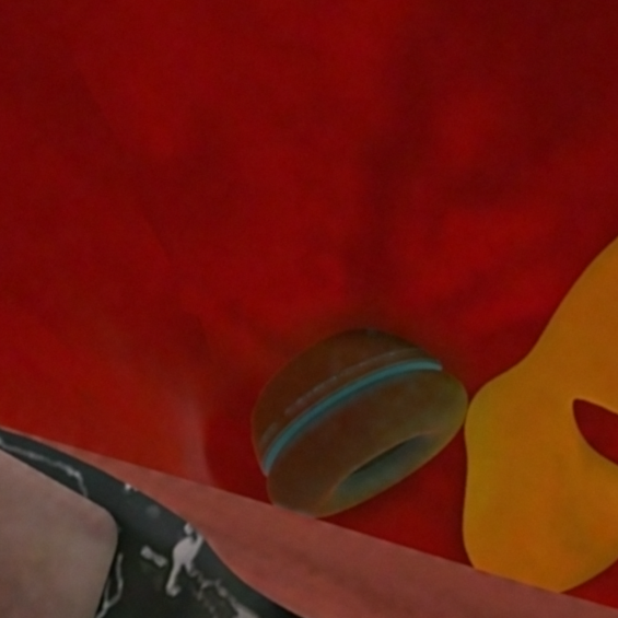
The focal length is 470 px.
In this image, the depth of the spot at (287, 63) is roughly 9.5 centimeters.
The spot at (33, 476) sits 15.9 centimeters from the camera.
The spot at (179, 203) lies at roughly 12.0 centimeters from the camera.
The camera is separated from the spot at (8, 467) by 14.8 centimeters.
